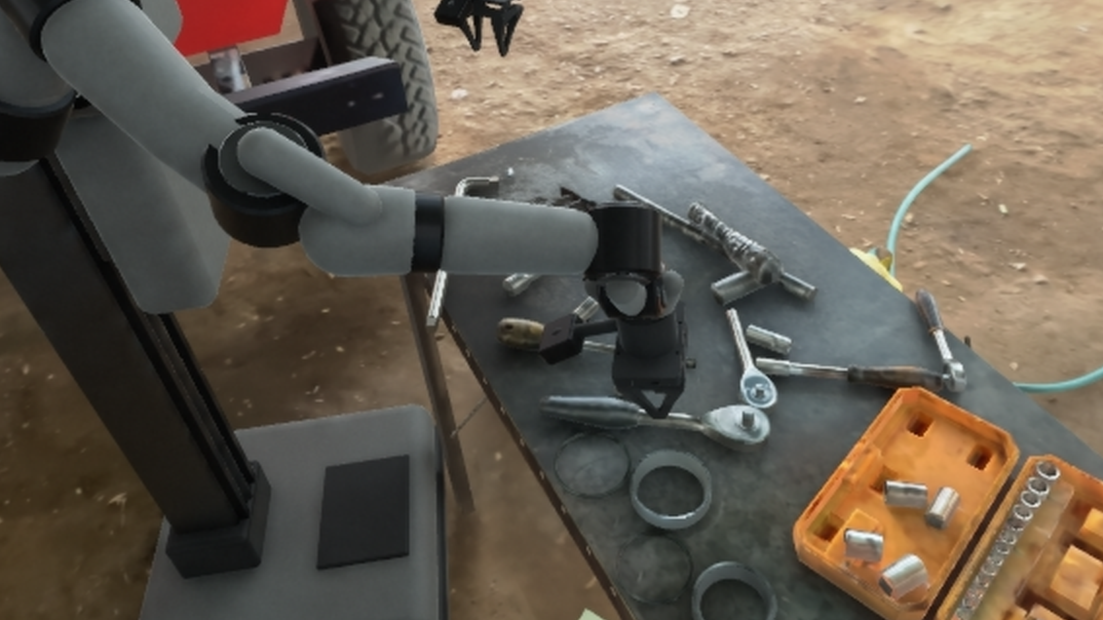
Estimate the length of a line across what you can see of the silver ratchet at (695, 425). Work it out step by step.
Actual size: about 22.5 cm
Endpoints: (559, 418), (771, 430)
Size in pixels = sqrt((771 - 559)^2 + (430 - 418)^2) = 212 px
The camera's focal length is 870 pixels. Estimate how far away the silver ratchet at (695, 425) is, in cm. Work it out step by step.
Distance = focal length * actual size / size in pixels = 870 * 22.5 / 212 = 92.3 cm
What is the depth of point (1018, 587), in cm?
76.9
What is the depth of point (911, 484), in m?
0.836
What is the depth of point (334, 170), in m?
0.630
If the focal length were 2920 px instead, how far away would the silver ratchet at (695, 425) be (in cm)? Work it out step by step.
Distance = focal length * actual size / size in pixels = 2920 * 22.5 / 212 = 309.9 cm
